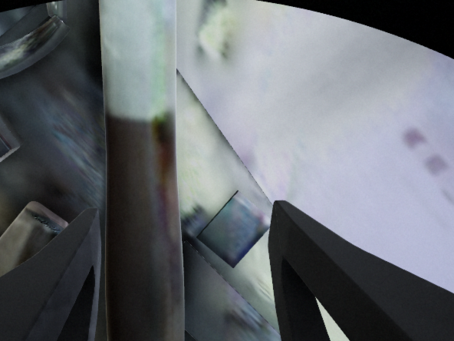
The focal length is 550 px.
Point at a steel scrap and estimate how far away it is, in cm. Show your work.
Location: (236, 226)
Endpoints: (214, 253), (256, 205)
Size in pixels = √((256 − 214)² + (253 − 205)²) = 64 px
Physical size ≈ 2.5 cm
Distance = focal length × physical size ÷ size in pixels = 550 × 2.5 ÷ 64 = 21.5 cm
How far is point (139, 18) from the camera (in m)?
0.167
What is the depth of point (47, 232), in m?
0.196
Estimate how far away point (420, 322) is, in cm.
7.0
